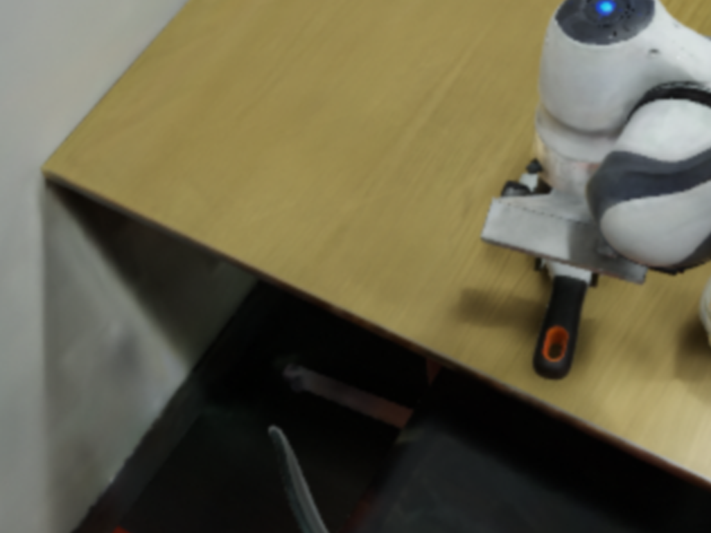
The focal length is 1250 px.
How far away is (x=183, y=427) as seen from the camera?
202.6cm

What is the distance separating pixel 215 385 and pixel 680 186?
1.318 m

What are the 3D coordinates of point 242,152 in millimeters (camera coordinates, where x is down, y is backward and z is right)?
(-129, -1403, -128)

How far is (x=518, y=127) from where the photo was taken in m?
1.388

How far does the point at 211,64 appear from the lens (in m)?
1.485

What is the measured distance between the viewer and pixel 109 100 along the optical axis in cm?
146.7

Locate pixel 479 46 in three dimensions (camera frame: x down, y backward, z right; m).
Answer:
(-0.257, -1.462, 0.144)

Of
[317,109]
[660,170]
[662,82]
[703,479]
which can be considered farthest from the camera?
[317,109]

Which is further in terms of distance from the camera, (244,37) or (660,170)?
(244,37)

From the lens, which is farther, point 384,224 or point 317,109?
point 317,109

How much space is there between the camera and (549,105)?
3.194 ft

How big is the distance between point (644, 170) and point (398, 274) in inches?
17.89

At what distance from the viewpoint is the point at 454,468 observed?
1.451 meters

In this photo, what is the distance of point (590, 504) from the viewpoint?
142.4cm

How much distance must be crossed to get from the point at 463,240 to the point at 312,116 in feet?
0.804

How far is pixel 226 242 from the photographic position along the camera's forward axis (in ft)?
4.374

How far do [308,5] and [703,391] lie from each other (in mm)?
669

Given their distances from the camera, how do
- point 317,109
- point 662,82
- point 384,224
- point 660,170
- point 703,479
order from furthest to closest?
point 317,109 > point 384,224 > point 703,479 > point 662,82 > point 660,170

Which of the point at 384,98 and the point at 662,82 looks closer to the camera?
the point at 662,82

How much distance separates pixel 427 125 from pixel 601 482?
17.50 inches

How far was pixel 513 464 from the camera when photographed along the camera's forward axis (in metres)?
1.452

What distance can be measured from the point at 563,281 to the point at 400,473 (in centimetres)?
34.0

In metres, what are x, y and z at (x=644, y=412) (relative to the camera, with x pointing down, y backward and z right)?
(0.134, -1.184, 0.265)
